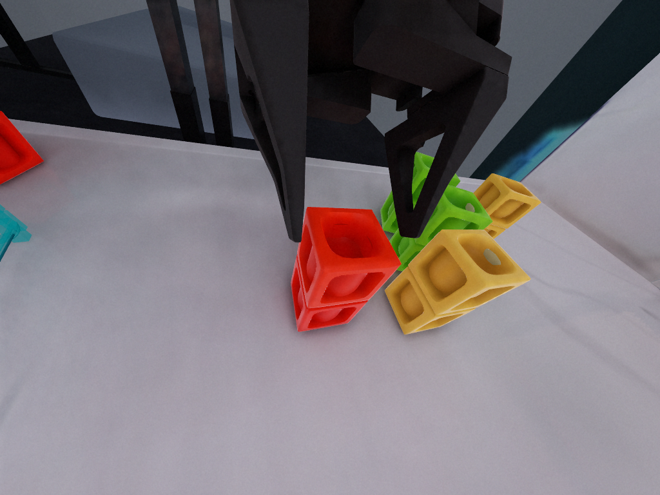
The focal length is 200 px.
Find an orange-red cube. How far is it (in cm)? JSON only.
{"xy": [347, 263], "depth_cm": 9.3}
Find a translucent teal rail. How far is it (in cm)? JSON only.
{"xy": [17, 227], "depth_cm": 13.8}
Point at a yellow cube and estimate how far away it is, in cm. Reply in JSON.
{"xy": [459, 274], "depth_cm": 12.8}
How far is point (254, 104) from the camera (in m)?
0.10
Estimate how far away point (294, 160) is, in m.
0.07
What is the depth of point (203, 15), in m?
0.47
